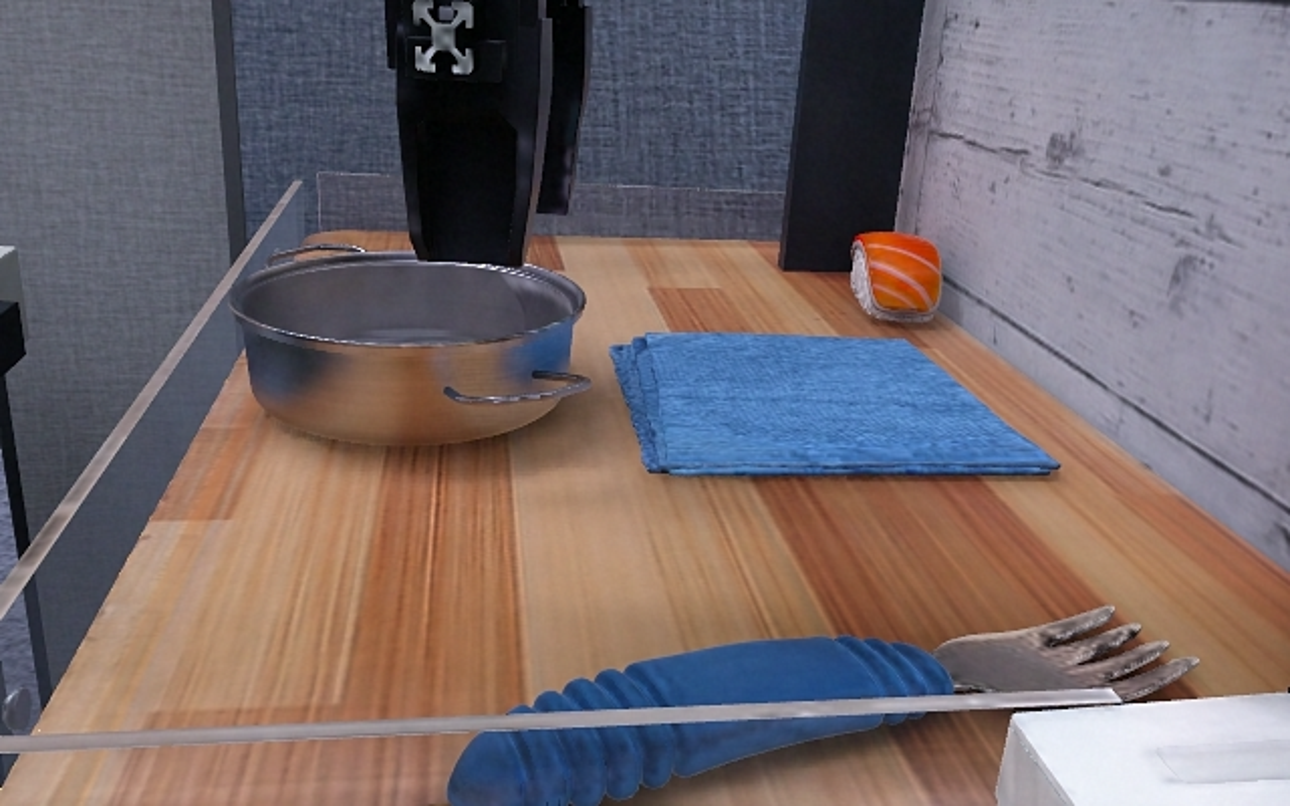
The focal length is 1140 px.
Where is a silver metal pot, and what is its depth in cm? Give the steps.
Position in the image: (400, 361)
Edge pixels: (244, 344), (571, 344)
Size in the image = 571 - 244 = 327 px
Real size ≈ 8.5 cm
Depth = focal length · real size / size in the image = 1140 · 8.5 / 327 = 29.6 cm
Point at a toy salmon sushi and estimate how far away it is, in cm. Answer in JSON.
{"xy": [899, 275], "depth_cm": 42.6}
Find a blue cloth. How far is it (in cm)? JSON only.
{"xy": [688, 383], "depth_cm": 33.6}
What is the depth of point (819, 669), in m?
0.183
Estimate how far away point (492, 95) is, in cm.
19.8
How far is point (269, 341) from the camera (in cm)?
29.0
